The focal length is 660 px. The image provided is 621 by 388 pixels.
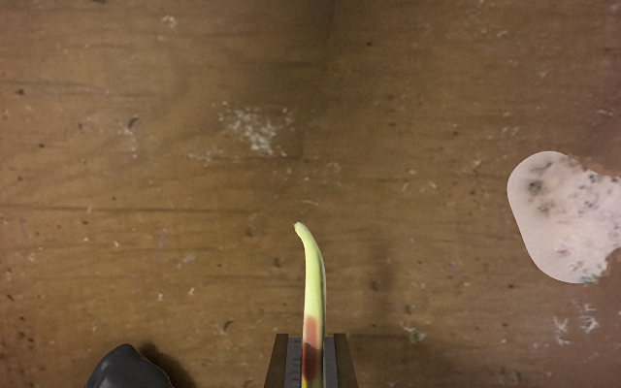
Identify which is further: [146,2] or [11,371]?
[11,371]

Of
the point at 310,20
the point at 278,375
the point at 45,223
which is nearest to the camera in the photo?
the point at 278,375

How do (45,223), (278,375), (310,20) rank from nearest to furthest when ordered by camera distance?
1. (278,375)
2. (310,20)
3. (45,223)

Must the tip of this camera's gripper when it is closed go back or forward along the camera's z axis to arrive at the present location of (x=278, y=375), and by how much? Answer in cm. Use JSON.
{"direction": "back", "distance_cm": 2.8}

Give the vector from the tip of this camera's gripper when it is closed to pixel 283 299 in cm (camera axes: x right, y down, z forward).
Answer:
(-1.0, -1.0, 3.7)

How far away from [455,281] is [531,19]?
0.090 meters

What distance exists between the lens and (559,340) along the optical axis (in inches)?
9.09

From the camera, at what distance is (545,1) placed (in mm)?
209

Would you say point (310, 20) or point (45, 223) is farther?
point (45, 223)

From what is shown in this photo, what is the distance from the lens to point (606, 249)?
22.3 centimetres

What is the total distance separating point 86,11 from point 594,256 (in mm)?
189

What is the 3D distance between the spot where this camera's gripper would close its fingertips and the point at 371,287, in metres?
0.043

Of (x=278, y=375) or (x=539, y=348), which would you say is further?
(x=539, y=348)

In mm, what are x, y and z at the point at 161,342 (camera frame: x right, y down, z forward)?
(-54, 54, 241)

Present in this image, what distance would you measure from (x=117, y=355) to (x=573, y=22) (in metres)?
0.186

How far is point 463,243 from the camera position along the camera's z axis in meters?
0.226

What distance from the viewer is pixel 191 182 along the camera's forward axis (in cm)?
22.8

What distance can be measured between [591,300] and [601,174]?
4.4 centimetres

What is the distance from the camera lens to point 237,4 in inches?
8.47

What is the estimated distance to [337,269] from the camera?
0.231 m

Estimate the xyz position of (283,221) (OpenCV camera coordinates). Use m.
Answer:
(-0.009, 0.010, 0.229)

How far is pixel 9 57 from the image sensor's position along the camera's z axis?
22.4cm

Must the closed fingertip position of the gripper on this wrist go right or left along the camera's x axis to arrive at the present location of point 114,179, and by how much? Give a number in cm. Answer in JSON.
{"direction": "left", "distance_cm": 6.8}

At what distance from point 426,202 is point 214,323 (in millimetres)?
87

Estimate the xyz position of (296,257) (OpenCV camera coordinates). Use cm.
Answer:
(-0.5, 2.2, 23.1)

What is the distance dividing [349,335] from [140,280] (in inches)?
3.05

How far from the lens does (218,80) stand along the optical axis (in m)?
0.221
